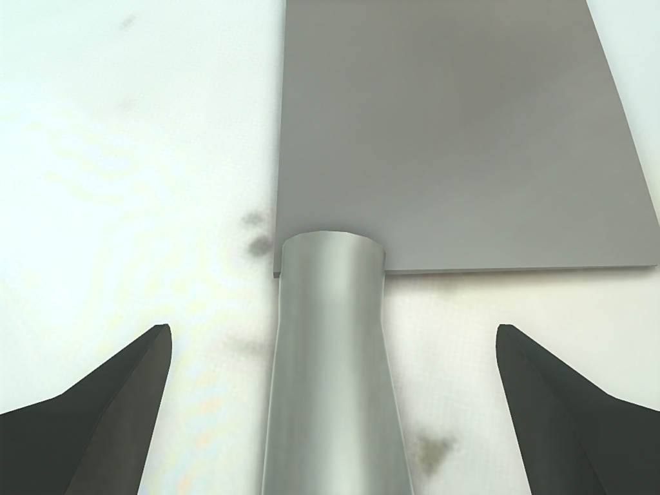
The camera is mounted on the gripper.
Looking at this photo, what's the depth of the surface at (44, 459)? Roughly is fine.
7cm

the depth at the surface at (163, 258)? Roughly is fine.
17cm

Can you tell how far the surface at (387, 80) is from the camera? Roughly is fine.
19cm

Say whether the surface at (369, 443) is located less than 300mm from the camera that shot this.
yes

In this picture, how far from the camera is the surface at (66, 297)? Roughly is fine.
16cm

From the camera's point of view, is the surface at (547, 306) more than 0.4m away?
no

